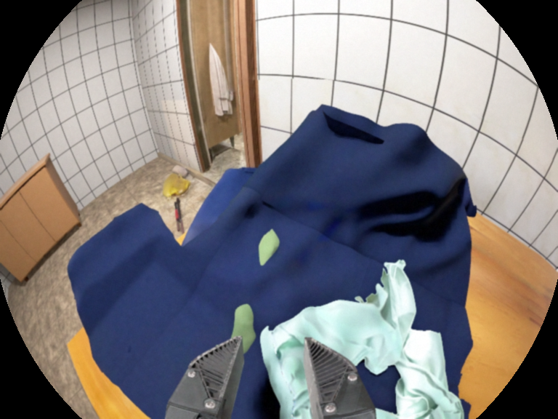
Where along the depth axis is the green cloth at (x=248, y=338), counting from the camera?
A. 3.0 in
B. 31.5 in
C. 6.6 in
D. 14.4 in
C

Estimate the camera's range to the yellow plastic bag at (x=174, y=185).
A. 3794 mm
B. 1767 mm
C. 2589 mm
B

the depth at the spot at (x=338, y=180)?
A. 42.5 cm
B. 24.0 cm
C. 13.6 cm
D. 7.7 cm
B

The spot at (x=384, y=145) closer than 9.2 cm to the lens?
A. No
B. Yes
A

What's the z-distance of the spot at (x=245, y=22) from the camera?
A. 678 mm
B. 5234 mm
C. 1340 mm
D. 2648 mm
A

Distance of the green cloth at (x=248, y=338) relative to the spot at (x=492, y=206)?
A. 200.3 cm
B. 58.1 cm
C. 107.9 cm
C

